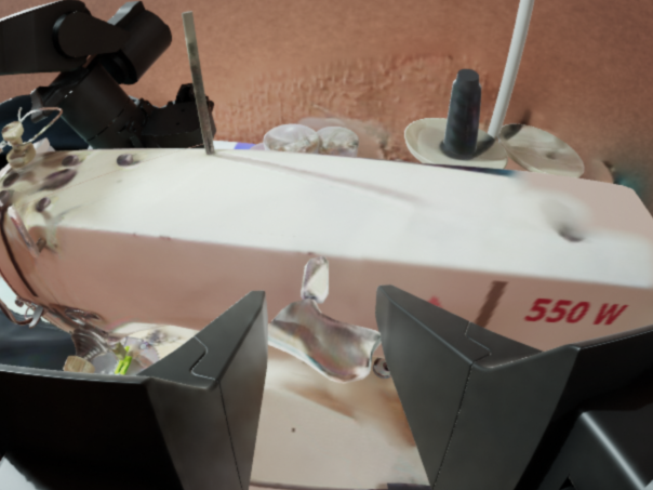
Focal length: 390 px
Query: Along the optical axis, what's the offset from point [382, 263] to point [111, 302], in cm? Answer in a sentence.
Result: The distance from the camera to point [111, 302] minus the distance to point [382, 263] comes out to 2.8 cm.
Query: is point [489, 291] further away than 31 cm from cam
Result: nope
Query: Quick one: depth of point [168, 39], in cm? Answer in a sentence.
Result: The scene depth at point [168, 39] is 31.7 cm.
